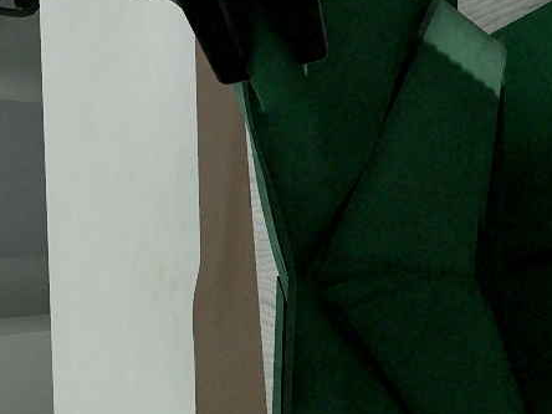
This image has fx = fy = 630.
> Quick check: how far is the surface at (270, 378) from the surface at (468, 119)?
It's about 257 millimeters.
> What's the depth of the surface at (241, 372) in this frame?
Estimated at 617 millimeters.
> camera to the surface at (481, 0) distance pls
Depth: 243 millimeters.
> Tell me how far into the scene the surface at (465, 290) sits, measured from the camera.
Estimated at 167 millimeters.
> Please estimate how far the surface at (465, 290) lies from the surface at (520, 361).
Roughly 26 millimeters.
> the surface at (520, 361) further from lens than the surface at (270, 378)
No
